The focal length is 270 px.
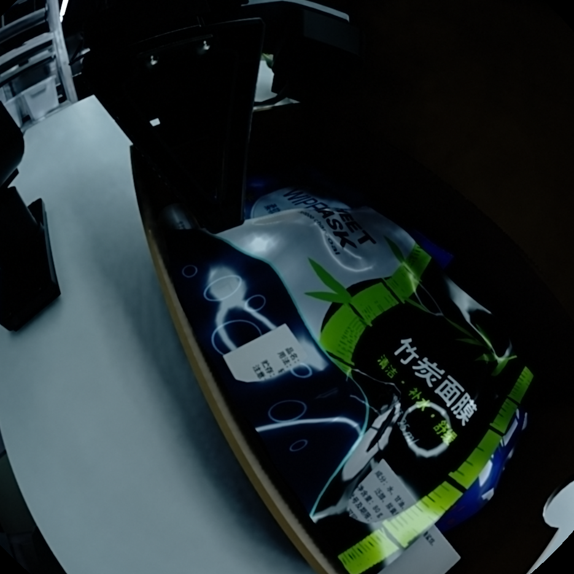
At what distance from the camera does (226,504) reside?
106mm

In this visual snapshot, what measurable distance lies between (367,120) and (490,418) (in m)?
0.189

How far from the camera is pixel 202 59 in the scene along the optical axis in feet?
0.232

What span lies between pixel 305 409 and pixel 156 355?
121 millimetres

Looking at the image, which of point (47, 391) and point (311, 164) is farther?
point (311, 164)

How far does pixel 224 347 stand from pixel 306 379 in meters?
0.032

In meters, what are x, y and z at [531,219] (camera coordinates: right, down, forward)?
(0.121, -0.032, 0.088)

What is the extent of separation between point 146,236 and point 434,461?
0.136 meters

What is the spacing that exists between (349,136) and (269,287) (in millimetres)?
136

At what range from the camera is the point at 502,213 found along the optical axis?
0.332ft

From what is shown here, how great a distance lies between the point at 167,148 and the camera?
0.076 meters

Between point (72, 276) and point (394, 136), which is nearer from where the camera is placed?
point (394, 136)

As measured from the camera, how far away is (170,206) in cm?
19.0

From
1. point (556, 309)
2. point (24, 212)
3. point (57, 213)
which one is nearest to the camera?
point (556, 309)

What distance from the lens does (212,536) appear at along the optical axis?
0.093 metres

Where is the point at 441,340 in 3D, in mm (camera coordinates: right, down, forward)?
(66, 23, 99)

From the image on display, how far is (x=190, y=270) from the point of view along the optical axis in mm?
111

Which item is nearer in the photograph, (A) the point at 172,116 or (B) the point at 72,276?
(A) the point at 172,116

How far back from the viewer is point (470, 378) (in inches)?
3.39

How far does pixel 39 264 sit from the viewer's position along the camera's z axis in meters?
0.165

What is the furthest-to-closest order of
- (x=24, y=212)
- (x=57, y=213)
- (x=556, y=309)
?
(x=57, y=213) → (x=24, y=212) → (x=556, y=309)

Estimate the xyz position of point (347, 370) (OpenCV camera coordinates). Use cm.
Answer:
(2.1, 2.9, 8.7)

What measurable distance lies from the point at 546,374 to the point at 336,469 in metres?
0.141
